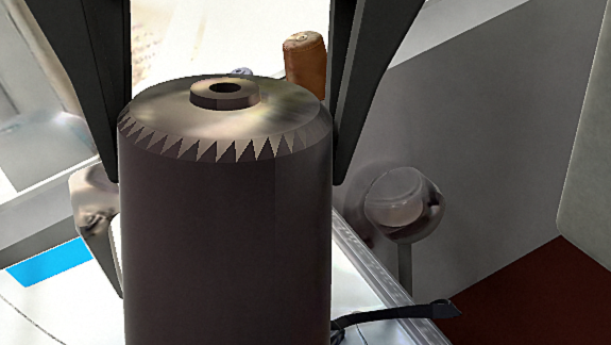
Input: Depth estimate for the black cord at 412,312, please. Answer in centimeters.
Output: 53.6 cm
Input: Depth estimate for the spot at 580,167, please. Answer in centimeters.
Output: 45.9 cm
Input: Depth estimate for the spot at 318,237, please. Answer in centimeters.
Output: 14.1 cm
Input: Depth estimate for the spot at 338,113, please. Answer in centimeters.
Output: 14.1 cm
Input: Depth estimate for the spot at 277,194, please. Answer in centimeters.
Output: 12.4 cm
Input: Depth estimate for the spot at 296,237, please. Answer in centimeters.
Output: 13.3 cm
